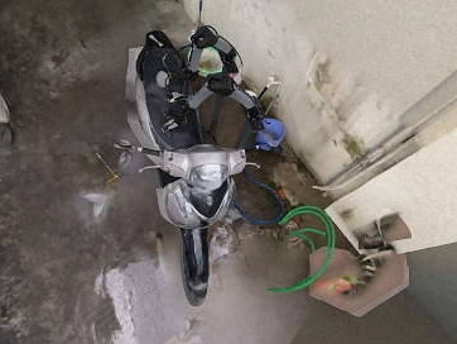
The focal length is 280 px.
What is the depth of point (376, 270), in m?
1.994
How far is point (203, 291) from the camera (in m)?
1.715
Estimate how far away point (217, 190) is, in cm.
160.1
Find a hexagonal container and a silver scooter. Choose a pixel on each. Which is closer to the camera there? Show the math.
Hexagonal container: at (349, 287), depth ≈ 189.5 cm
Silver scooter: at (198, 180), depth ≈ 143.8 cm
Compare the depths: 143.8 < 189.5
Closer to the camera: silver scooter
